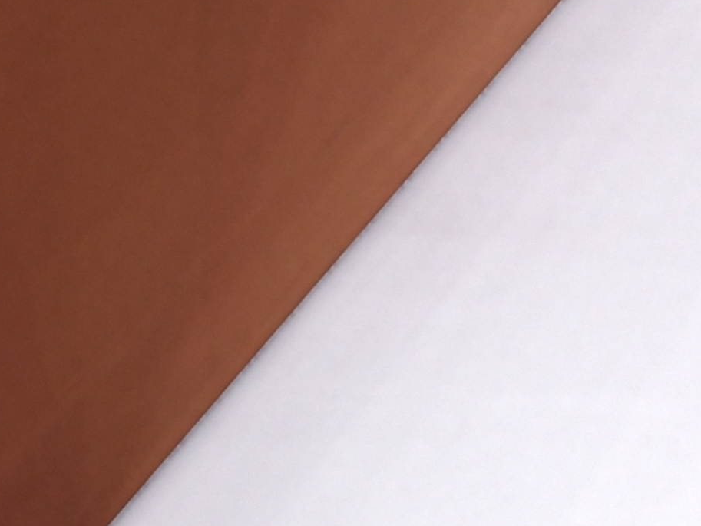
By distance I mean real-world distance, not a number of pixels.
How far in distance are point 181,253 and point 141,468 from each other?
1.87 inches

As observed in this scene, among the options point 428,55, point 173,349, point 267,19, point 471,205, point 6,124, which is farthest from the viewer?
point 471,205

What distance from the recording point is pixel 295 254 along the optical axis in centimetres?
35.4

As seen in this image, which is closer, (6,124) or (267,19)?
(6,124)

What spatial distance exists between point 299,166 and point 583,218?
0.096m

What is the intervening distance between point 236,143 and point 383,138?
80 millimetres

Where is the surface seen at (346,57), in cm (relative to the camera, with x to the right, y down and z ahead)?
(-0.1, -3.7, 33.2)

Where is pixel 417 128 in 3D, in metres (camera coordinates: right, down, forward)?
(0.014, -0.029, 0.396)

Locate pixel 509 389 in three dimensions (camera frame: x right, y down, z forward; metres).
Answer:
(0.031, 0.025, 0.365)

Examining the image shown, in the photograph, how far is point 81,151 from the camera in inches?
9.73

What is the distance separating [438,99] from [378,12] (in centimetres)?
6.6

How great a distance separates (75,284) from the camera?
0.868 ft

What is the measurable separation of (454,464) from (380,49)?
7.9 cm

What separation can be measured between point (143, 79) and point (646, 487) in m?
0.144

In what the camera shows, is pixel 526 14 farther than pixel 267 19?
Yes

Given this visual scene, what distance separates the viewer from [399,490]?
34.1 cm

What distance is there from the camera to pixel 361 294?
0.379 m

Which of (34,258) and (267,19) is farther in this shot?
(267,19)

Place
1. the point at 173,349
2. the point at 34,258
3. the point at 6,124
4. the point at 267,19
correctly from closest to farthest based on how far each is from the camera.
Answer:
the point at 6,124
the point at 34,258
the point at 267,19
the point at 173,349

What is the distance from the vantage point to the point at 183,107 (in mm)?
273

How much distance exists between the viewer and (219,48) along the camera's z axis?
27.6 cm

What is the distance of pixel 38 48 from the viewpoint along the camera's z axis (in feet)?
0.735

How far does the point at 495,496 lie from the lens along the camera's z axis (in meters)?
0.343
